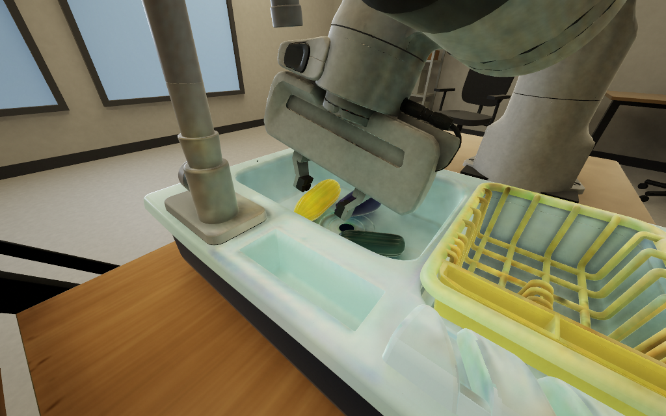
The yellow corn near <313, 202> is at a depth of 0.279 m.
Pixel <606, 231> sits 0.205 m from the camera.
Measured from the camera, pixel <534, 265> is 0.236 m away.
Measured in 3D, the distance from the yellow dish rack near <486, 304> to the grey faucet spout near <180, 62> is 0.203 m.
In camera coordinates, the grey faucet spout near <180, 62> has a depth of 0.128 m.
